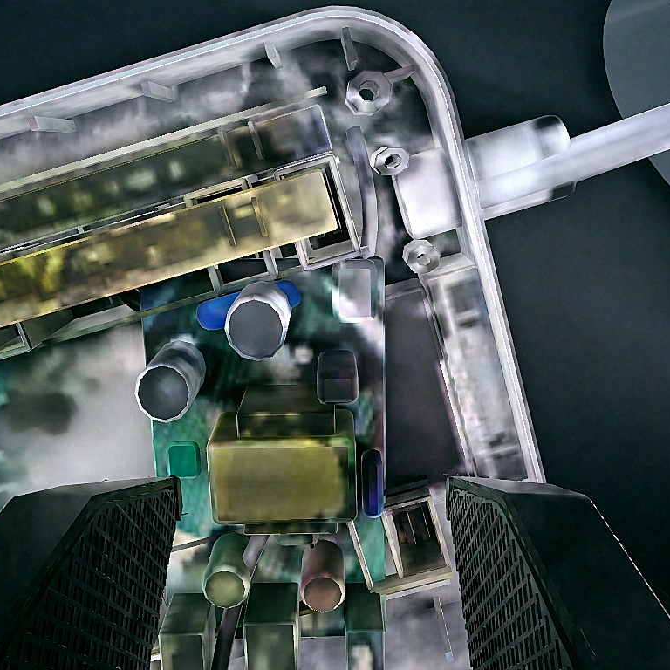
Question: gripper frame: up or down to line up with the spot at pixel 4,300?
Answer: It's up.

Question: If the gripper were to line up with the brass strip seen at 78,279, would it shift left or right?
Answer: Confirmed: left.

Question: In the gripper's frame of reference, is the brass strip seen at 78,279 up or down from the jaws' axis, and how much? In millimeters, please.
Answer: It's 25 millimeters up in the gripper's frame.

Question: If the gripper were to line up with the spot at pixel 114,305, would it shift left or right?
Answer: Confirmed: left.

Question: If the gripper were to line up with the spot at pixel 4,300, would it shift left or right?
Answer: Confirmed: left.

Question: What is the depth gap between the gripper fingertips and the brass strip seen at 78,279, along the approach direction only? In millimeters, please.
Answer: 12 millimeters in the pointing direction.

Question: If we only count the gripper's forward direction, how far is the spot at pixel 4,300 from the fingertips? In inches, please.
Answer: About 0.5 inches.

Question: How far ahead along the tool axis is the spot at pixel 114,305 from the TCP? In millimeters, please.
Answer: About 30 millimeters, forward only.

